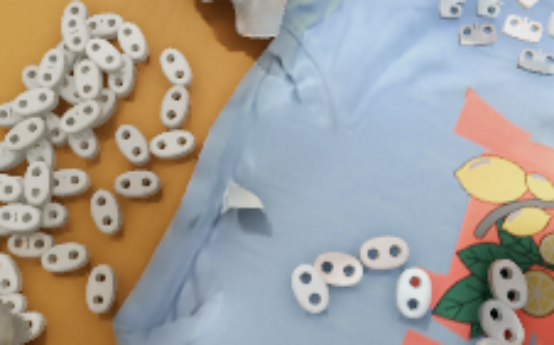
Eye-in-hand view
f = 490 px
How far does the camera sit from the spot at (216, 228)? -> Approximately 23.4 cm.
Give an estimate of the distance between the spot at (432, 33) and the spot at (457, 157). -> roughly 6.6 cm
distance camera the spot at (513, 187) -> It's 23.6 cm away.
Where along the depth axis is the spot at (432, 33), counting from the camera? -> Roughly 25.4 cm from the viewpoint.
